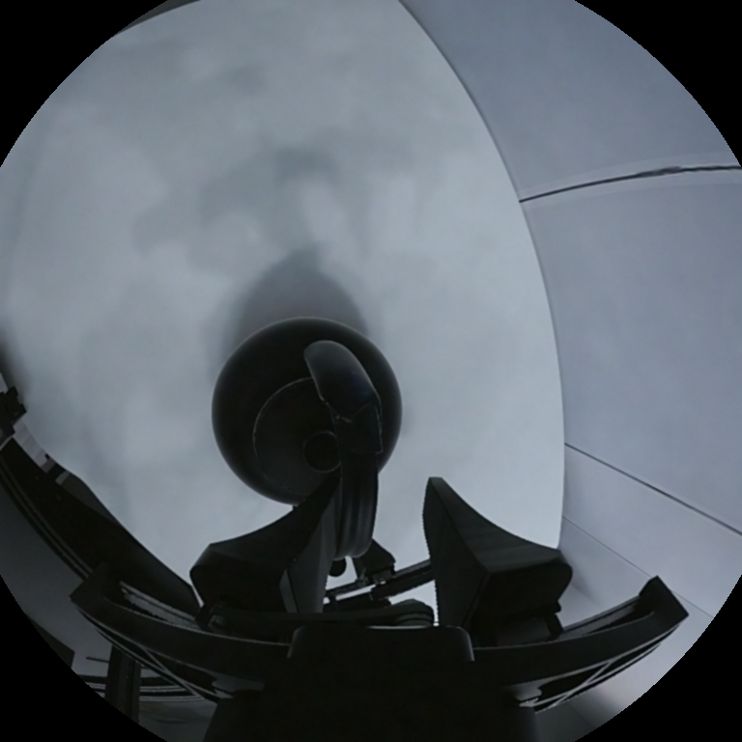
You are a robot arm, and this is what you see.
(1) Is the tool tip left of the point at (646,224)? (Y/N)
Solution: Y
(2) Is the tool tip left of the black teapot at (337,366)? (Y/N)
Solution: N
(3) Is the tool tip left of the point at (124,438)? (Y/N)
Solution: N
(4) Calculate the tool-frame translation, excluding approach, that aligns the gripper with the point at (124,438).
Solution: It's 22.7 cm to the left and 2.1 cm down in the gripper's frame.
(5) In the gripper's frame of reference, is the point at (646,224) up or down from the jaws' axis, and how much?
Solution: The up/down move of the end effector in its own frame that lines it up with the point at (646,224) is 17.7 cm up.
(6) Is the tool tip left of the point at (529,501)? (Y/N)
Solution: Y
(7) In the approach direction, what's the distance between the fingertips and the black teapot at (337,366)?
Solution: That'd be 0.8 cm.
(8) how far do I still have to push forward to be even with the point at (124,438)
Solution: 5.8 cm more.
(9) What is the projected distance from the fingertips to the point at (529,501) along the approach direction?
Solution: 27.5 cm or so.
